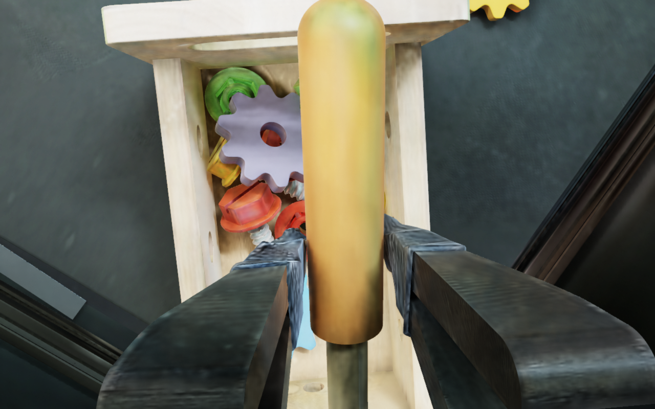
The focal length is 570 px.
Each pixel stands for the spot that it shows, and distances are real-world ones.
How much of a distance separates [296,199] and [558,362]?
249mm

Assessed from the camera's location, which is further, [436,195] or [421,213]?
[436,195]

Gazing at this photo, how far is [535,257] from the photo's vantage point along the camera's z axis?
328 mm

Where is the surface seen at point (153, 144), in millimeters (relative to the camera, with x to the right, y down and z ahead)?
(-98, -34, 320)

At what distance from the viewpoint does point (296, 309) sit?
0.130 m

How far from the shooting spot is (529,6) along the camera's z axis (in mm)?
326

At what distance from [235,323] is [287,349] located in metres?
0.034

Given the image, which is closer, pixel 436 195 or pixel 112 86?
pixel 112 86

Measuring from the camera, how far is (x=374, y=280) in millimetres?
139

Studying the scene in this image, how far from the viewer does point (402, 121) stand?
0.257 meters

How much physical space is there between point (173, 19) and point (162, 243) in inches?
6.67

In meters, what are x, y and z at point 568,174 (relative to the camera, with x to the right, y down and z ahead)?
(0.145, -0.018, 0.342)

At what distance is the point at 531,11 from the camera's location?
1.070ft

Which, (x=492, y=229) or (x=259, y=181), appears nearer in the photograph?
(x=259, y=181)

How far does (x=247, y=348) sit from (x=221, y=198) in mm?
238

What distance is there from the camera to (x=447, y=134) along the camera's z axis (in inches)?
13.10

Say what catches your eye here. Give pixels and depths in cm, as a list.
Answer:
- purple gear [282, 111]: 28.5 cm
- orange handled screwdriver [326, 93]: 12.0 cm
- red screw [240, 213]: 28.6 cm

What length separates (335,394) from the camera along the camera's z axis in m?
0.155
